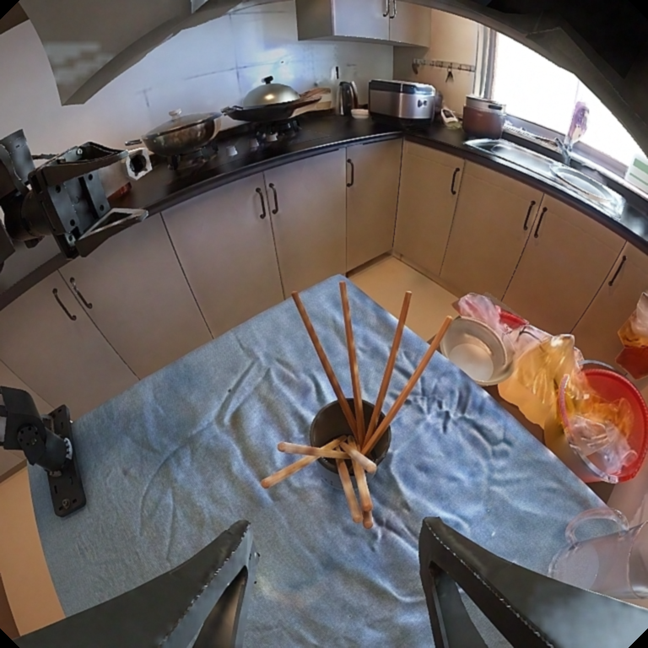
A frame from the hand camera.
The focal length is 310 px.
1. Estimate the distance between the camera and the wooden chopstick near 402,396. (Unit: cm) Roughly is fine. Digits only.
27
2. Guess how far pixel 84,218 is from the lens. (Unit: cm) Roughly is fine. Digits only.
23
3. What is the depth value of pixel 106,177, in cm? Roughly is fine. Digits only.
25
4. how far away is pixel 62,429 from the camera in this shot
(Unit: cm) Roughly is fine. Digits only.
37
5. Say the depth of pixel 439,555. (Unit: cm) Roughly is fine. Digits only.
6
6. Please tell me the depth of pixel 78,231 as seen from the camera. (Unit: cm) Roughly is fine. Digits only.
23
